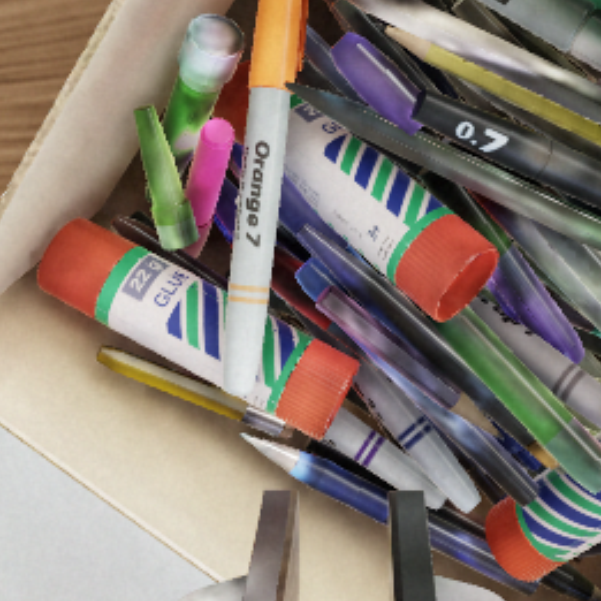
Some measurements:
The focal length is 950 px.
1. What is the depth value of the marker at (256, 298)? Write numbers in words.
Eleven inches.
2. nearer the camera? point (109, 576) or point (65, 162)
Point (65, 162).
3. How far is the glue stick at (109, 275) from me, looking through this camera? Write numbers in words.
Twelve inches.
